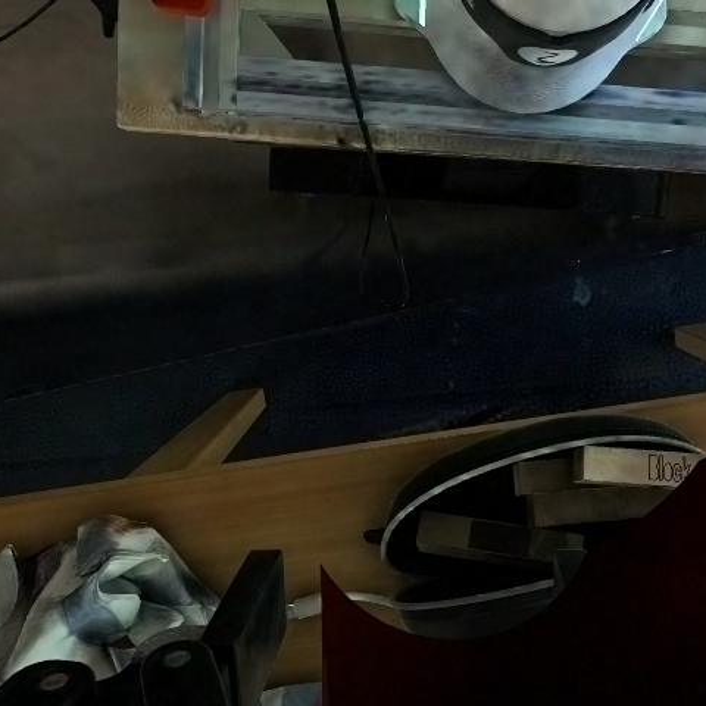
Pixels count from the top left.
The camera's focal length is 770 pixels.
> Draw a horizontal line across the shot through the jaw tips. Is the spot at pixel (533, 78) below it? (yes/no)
No.
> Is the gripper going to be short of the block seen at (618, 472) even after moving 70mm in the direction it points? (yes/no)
Yes.
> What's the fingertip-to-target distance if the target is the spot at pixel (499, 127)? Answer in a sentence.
It measures 427mm.
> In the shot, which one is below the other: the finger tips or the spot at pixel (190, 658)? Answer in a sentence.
The spot at pixel (190, 658) appears below the finger tips in the shot.
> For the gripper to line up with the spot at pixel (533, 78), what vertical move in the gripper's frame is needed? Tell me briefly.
146mm up in the wrist view.
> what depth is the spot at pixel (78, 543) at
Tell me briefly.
Close to 356mm.
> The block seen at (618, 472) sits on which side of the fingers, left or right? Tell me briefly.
Easy: right.
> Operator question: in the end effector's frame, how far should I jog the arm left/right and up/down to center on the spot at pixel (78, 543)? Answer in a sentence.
It's 167mm left and 76mm down in the gripper's frame.
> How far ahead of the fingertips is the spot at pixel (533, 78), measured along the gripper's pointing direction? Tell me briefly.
Roughly 348mm.
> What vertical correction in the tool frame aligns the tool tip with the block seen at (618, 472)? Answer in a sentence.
The gripper should go 33mm down.
